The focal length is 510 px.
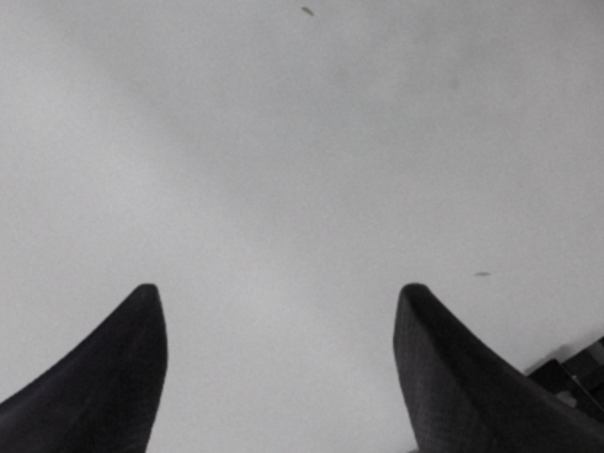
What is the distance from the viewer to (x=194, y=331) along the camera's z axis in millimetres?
216

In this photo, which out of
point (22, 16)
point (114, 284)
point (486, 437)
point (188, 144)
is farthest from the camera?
point (114, 284)

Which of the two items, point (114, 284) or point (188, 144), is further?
point (114, 284)

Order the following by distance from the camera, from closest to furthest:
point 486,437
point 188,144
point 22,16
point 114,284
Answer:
point 486,437 → point 22,16 → point 188,144 → point 114,284

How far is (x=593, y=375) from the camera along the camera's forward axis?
35.5 centimetres

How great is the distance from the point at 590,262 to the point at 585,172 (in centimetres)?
4.7

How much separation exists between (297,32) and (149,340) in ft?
0.37

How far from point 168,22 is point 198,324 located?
11.9cm

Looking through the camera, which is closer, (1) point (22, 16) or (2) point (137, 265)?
(1) point (22, 16)

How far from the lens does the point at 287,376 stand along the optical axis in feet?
0.78

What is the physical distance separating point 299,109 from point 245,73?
0.075 ft

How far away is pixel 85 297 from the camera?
0.20 meters

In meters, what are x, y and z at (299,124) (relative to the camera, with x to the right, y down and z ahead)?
(-0.001, -0.037, 0.183)

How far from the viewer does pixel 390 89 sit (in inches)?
7.21

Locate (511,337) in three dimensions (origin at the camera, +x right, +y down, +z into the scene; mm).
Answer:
(100, 53, 250)

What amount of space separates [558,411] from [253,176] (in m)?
0.13

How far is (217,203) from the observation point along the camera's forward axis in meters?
0.19

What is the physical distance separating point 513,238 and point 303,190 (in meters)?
0.10

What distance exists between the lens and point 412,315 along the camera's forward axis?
0.366 feet

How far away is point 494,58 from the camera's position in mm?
185

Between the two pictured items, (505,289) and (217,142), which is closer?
(217,142)

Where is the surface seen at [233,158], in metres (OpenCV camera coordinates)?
(-0.025, -0.025, 0.184)

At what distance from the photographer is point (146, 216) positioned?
0.19 metres
